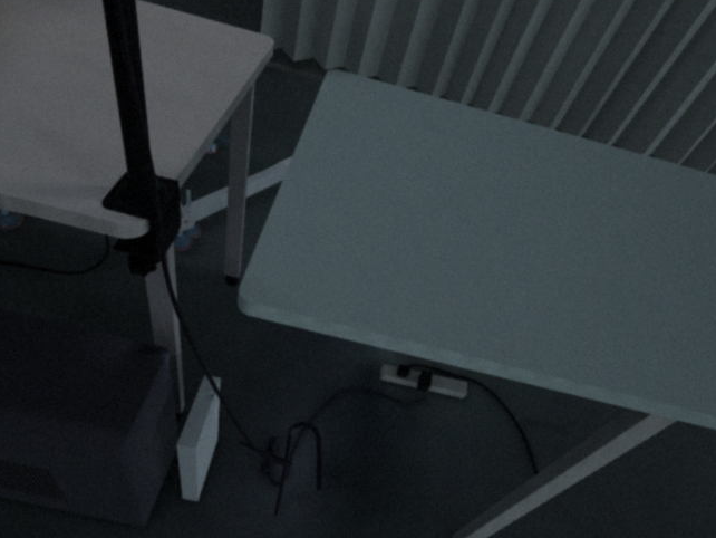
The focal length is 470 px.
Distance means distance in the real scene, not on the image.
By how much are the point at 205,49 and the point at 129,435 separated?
2.207 feet

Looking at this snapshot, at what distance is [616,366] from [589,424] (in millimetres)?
988

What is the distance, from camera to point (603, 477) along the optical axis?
1311 millimetres

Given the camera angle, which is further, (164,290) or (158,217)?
(164,290)

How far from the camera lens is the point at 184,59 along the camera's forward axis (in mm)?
814

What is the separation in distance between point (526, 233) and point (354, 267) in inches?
11.31

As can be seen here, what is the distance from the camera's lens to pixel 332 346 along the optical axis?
138.6 centimetres

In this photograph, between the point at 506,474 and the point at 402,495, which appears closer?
the point at 402,495

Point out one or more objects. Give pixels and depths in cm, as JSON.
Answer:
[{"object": "side table", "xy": [661, 320], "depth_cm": 63.8}, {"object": "dark rectangular box", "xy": [28, 374], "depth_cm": 72.8}, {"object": "thin upright box", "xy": [201, 412], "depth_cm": 87.0}, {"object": "power strip", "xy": [405, 376], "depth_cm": 133.3}]

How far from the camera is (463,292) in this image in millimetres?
587

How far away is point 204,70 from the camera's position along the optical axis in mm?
805

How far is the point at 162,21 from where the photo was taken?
2.921 feet

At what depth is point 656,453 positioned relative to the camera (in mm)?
1400

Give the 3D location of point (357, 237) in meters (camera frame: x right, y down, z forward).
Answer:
(-0.001, -0.042, 0.611)

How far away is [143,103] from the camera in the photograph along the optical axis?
0.478 meters

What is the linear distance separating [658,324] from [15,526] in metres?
1.199

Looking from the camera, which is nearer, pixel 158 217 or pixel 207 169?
pixel 158 217

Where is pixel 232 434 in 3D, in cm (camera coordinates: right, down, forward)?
(-30.4, 40.0, 115.5)
